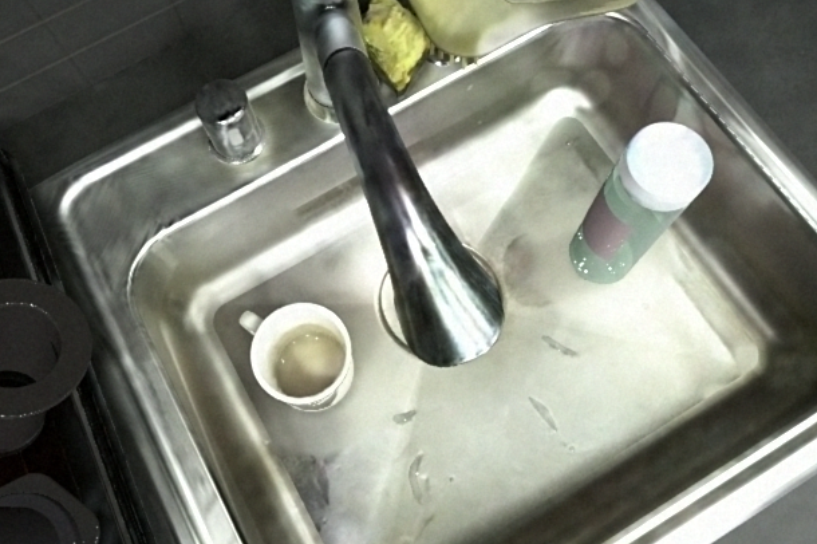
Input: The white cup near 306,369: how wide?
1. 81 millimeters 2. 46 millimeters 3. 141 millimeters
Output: 1
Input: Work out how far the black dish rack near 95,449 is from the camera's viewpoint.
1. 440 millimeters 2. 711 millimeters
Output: 1
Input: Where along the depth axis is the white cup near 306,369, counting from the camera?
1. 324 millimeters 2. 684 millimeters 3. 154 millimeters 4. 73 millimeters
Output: 2
